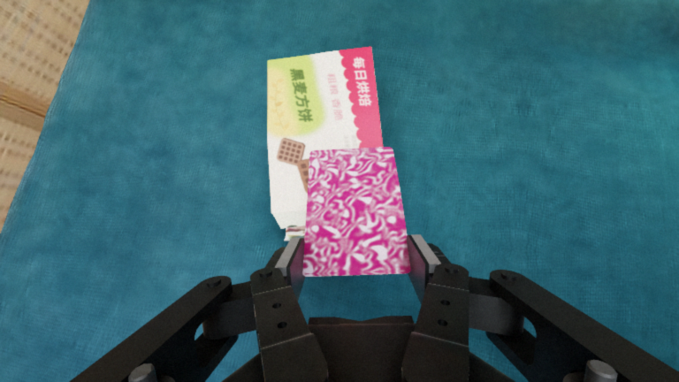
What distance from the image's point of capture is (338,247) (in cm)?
14.9

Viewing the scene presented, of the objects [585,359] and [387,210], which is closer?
[585,359]

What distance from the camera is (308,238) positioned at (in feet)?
0.503

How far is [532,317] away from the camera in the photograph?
8.1 cm

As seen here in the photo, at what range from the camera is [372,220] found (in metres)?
0.157

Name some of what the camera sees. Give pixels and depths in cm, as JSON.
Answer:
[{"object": "playing card", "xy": [368, 221], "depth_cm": 15.7}]

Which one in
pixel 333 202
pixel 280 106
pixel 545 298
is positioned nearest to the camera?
pixel 545 298

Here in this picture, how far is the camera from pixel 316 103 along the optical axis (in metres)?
0.247

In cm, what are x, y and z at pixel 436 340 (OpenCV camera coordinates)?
(2.1, 3.3, 6.0)

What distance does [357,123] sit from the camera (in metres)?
0.240

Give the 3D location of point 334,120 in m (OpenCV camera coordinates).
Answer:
(-0.004, -0.062, 0.243)

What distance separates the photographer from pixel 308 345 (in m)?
0.060

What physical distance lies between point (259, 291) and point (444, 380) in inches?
2.58

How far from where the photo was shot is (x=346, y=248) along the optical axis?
0.488 feet

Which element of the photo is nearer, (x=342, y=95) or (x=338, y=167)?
(x=338, y=167)

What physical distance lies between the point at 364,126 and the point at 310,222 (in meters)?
0.116

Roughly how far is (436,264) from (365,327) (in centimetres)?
4.8

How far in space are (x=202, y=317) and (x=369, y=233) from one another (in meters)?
0.091
